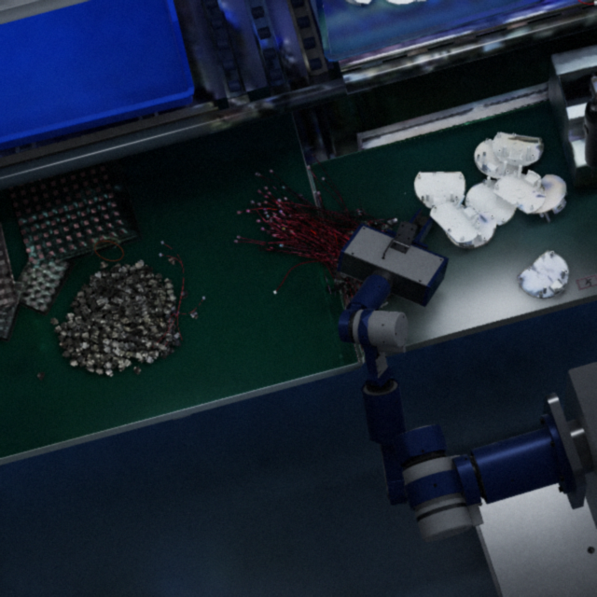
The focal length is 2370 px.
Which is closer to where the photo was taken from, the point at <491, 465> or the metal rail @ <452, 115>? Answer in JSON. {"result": "point at <491, 465>"}
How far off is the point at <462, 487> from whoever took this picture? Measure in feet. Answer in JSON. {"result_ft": 11.1}
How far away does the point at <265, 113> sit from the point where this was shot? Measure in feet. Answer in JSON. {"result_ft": 12.3}
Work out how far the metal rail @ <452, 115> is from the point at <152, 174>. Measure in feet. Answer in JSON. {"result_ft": 1.7}
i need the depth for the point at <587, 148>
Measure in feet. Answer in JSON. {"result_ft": 12.0}
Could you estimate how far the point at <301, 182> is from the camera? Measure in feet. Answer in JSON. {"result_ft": 12.8}
